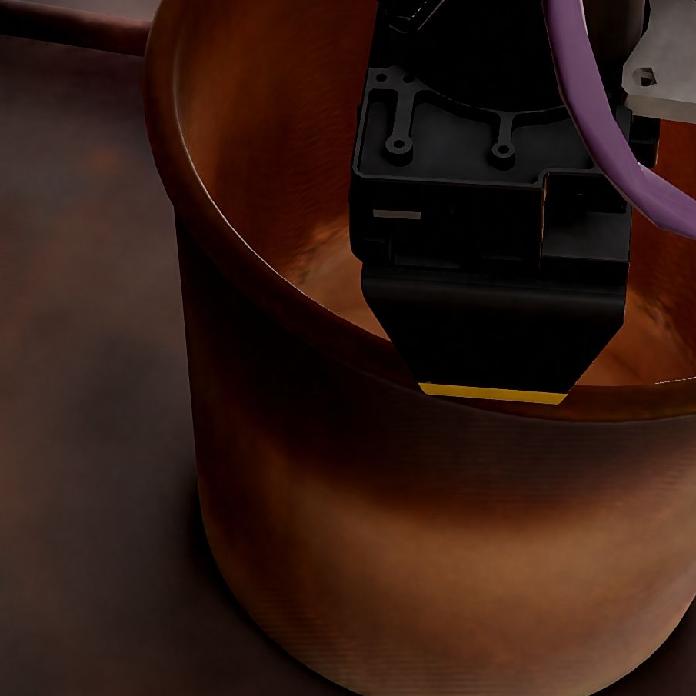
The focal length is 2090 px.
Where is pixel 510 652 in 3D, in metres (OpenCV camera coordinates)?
(0.056, 0.106, 0.726)

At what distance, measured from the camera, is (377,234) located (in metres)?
0.471

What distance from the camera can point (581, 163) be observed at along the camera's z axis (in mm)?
454

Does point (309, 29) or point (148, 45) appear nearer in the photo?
point (148, 45)

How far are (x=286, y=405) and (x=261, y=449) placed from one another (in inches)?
1.58

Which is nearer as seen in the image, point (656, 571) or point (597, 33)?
point (597, 33)

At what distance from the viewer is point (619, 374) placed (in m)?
0.878

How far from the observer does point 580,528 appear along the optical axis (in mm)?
655

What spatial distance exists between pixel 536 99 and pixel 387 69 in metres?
0.036

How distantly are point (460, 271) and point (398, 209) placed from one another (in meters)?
0.029

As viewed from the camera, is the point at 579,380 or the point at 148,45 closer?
the point at 148,45

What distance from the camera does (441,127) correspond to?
0.463m

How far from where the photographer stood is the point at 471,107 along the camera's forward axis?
461 millimetres

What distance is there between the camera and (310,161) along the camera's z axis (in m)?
0.809

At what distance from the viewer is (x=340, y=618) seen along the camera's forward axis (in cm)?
73.2

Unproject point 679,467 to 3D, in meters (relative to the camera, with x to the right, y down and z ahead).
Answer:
(0.101, 0.036, 0.636)

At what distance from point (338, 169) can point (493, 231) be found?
1.215ft

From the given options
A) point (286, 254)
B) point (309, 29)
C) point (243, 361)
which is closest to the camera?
point (243, 361)

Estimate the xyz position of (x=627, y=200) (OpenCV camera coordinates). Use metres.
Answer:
(0.048, -0.025, 0.357)

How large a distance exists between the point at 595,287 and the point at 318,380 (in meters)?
0.164

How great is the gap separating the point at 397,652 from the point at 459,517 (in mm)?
102

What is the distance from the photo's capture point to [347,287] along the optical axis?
87.5 centimetres

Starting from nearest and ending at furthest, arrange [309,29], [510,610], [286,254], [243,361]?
[243,361], [510,610], [309,29], [286,254]
